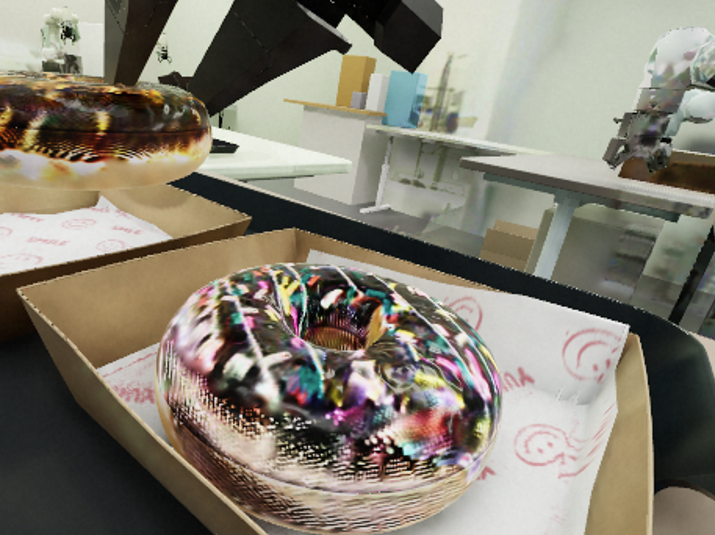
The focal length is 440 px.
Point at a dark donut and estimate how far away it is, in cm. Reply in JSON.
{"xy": [391, 443], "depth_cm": 8.8}
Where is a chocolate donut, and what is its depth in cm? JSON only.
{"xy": [74, 118], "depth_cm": 12.5}
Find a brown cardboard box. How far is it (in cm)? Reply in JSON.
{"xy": [133, 319], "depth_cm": 14.9}
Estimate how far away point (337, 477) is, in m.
0.086
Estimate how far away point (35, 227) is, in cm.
25.0
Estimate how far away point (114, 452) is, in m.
0.117
